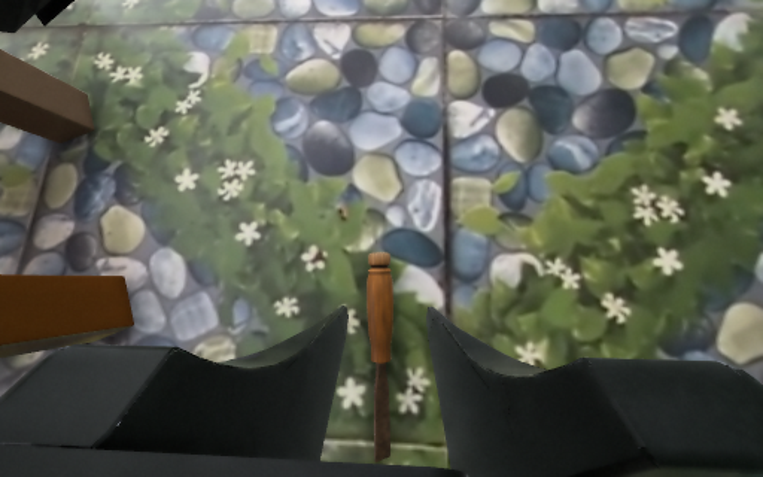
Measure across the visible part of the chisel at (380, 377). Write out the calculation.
Real size: about 15.4 cm
Edge pixels: (380, 252), (380, 460)
Apparent size = 460 - 252 = 208 px
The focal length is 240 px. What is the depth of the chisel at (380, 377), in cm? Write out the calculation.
Depth = focal length * real size / apparent size = 240 * 15.4 / 208 = 17.8 cm
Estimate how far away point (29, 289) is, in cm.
16.0
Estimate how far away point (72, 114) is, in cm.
22.8
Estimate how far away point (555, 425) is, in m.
0.036
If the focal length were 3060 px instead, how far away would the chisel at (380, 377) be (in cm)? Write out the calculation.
Depth = focal length * real size / apparent size = 3060 * 15.4 / 208 = 226.6 cm
